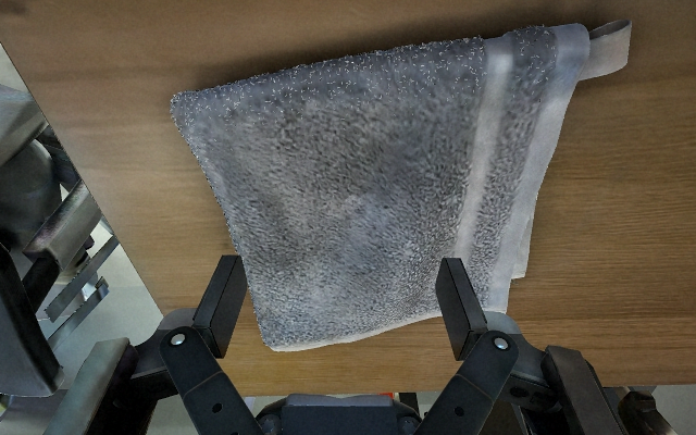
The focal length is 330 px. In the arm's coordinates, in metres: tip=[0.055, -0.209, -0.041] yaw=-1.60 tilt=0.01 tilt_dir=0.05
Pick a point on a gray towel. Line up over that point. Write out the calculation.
Gray towel: pixel (330, 216)
Where the gripper would land: (343, 221)
Offset right in the image ≈ -0.007 m
Offset up in the image ≈ 0.003 m
Image right, in the arm's axes = (cos(yaw), sin(yaw)) = (cos(-1.60), sin(-1.60)) = (-0.029, -1.000)
Image up, in the arm's axes = (-sin(yaw), cos(yaw)) = (1.000, -0.029)
Move = offset right × image right + offset up × image up = -0.007 × (-0.029, -1.000) + 0.003 × (1.000, -0.029) = (0.003, 0.007) m
Goal = tip + move = (0.055, -0.209) + (0.003, 0.007) = (0.058, -0.202) m
Length of the move = √(0.003² + 0.007²) = 0.008 m
Lined up before the move (within 0.02 m)? 0.008 < 0.02, so yes
